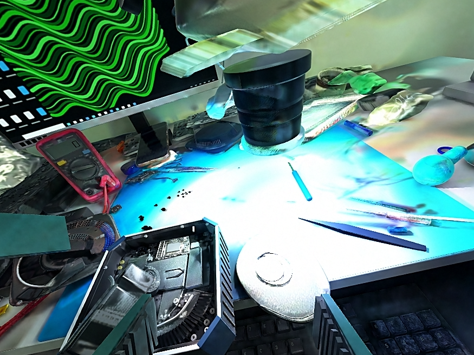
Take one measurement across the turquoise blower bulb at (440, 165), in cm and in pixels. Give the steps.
True span ≈ 3.3 cm
Edges: (437, 154), (446, 181)
Span in the image = √((446 - 437)² + (181 - 154)²) = 28 px
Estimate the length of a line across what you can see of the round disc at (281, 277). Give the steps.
True span ≈ 7.9 cm
Edges: (261, 308), (304, 244)
Span in the image = √((304 - 261)² + (308 - 244)²) = 77 px
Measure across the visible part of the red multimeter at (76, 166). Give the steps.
True span ≈ 7.1 cm
Edges: (65, 178), (95, 149)
Span in the image = √((95 - 65)² + (178 - 149)²) = 42 px
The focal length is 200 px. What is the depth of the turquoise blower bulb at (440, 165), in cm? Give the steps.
Distance = focal length × true span / span in the image = 200 × 3.3 / 28 = 23.6 cm
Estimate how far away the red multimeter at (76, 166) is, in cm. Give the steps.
Distance = focal length × true span / span in the image = 200 × 7.1 / 42 = 33.8 cm
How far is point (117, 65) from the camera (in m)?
0.40
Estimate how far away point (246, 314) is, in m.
0.34
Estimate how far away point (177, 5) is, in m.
0.10
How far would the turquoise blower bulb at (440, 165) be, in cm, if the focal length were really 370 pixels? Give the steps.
Distance = focal length × true span / span in the image = 370 × 3.3 / 28 = 43.6 cm
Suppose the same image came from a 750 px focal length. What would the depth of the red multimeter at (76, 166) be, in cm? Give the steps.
Distance = focal length × true span / span in the image = 750 × 7.1 / 42 = 126.8 cm
